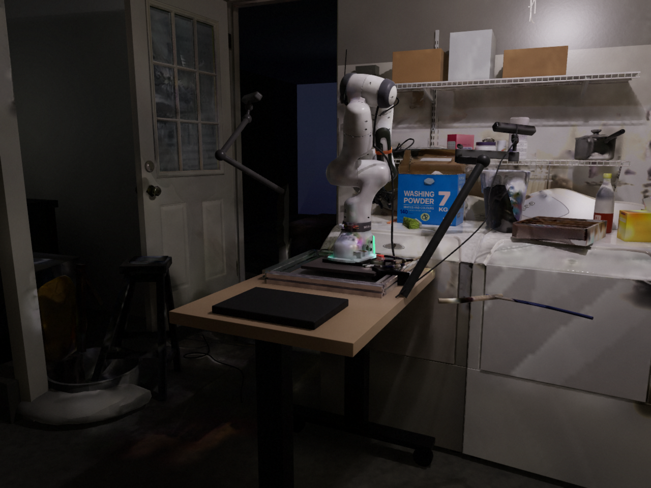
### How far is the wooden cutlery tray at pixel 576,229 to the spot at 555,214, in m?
approx 0.53 m

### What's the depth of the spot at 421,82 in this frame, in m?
Somewhere near 2.60 m.

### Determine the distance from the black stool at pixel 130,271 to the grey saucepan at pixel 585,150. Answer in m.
The distance is about 2.28 m.

